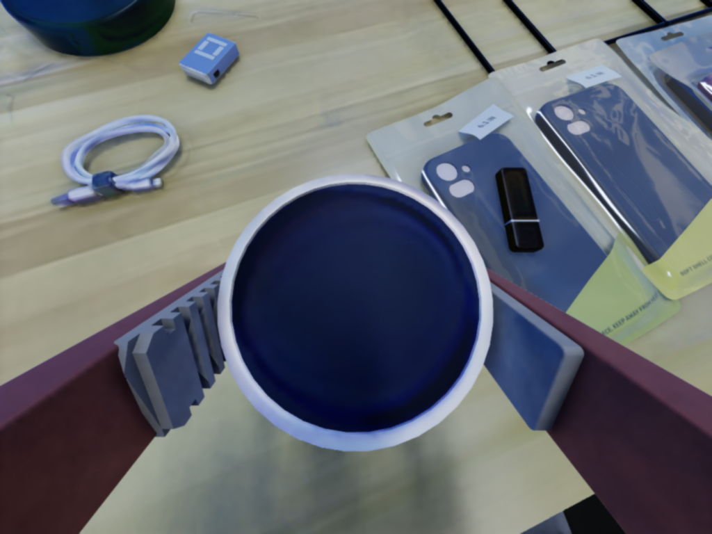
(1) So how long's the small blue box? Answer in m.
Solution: I'd put the small blue box at 0.04 m.
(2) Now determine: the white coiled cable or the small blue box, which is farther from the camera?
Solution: The small blue box is farther.
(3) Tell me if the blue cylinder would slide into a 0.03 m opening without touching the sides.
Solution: No.
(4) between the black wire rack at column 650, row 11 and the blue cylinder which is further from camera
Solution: That would be the black wire rack.
